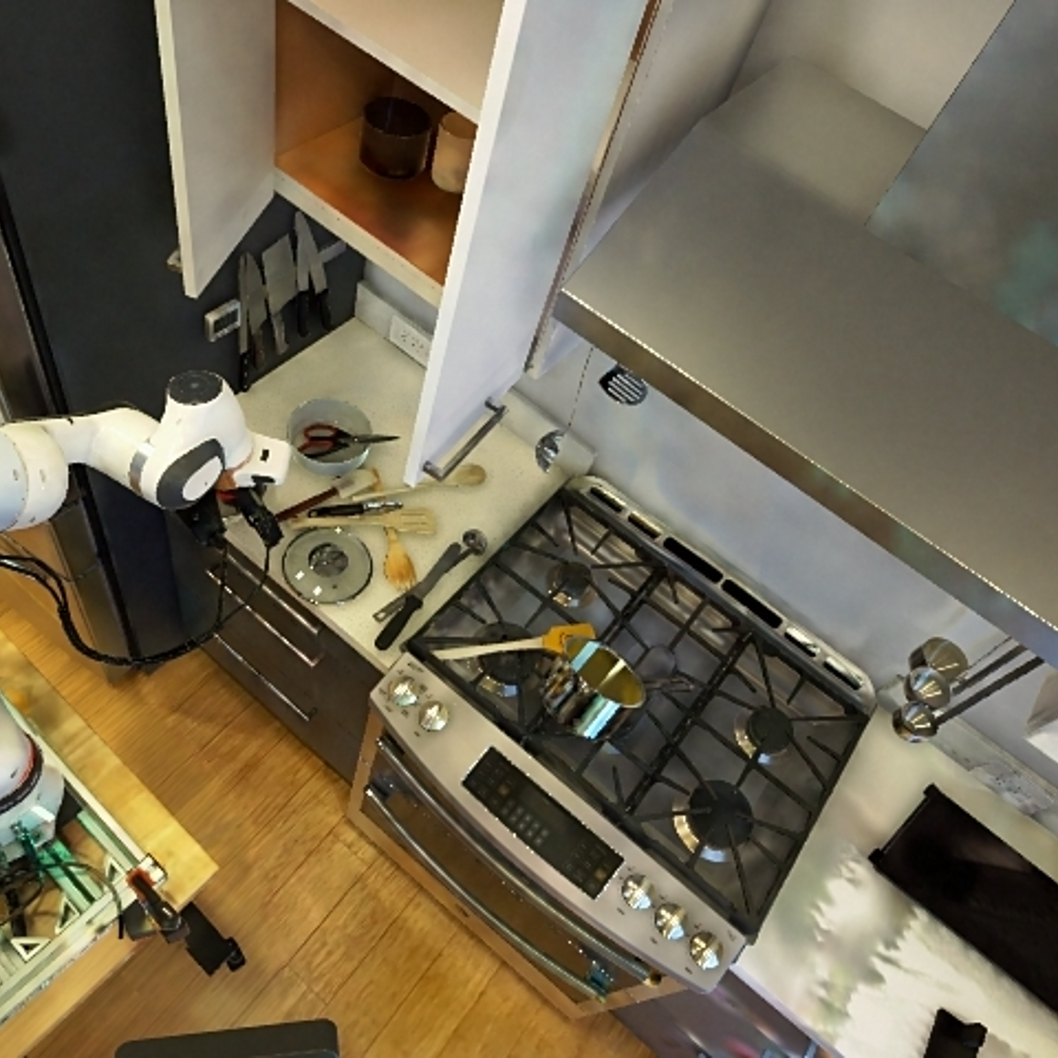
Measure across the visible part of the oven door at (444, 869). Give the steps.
Actual span ~ 75.4 cm
Edge pixels: (352, 787), (604, 1011)
Span in pixels = sqrt((604 - 352)**2 + (1011 - 787)**2) = 337 px
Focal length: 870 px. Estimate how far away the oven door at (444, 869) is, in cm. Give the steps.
Distance = focal length * actual span / span in pixels = 870 * 75.4 / 337 = 194.7 cm
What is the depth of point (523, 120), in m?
0.82
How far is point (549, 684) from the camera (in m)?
1.52
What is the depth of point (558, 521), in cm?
187.7
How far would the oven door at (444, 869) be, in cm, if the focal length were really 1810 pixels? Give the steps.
Distance = focal length * actual span / span in pixels = 1810 * 75.4 / 337 = 405.0 cm
